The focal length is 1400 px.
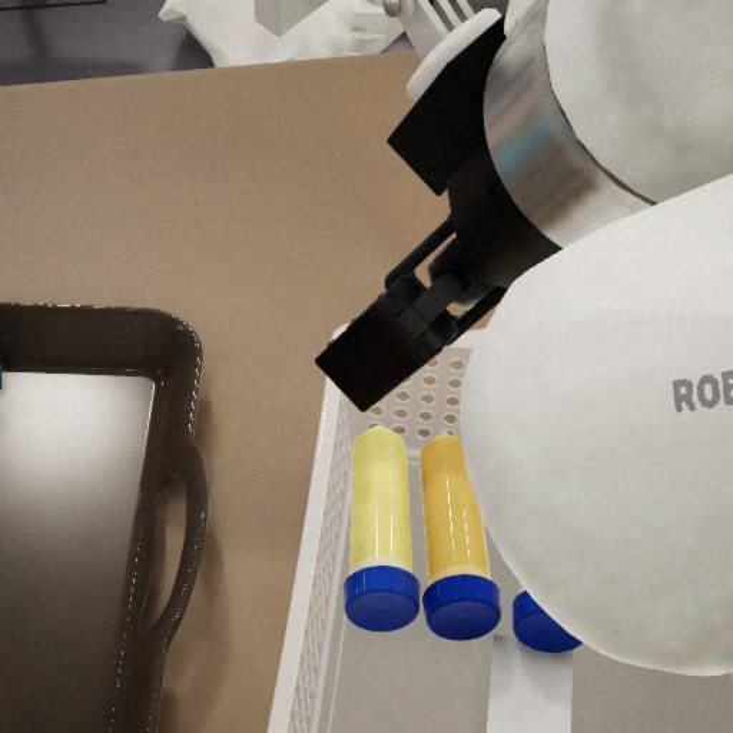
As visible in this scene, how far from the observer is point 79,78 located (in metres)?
2.380

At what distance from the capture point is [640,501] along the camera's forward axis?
0.846ft

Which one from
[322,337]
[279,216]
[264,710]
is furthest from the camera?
[279,216]

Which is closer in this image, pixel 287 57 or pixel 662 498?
pixel 662 498

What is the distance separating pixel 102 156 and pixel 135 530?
28.5 centimetres

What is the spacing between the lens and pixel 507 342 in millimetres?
284

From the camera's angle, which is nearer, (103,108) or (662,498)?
(662,498)

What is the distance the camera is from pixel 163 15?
2.348 meters

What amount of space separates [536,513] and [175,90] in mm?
668

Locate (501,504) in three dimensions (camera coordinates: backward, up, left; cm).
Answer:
(-29.1, -2.9, -2.8)

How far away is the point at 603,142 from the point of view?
0.366 metres

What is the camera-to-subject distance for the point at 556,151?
0.382 m

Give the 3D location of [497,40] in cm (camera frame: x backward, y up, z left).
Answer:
(-43.5, 10.1, -4.1)

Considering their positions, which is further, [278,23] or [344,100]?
[344,100]

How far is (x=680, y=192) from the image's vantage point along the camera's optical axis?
1.203 ft

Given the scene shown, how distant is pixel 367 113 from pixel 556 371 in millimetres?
639

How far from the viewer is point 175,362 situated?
0.714m

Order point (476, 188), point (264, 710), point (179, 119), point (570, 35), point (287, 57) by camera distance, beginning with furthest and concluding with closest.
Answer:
point (287, 57) → point (179, 119) → point (264, 710) → point (476, 188) → point (570, 35)

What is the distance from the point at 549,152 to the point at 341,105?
52.3cm

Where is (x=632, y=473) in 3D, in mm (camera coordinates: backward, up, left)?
(-257, -20, -49)

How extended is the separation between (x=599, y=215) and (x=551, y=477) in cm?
13.5

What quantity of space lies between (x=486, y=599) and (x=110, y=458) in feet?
0.665

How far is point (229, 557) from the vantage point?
2.140ft
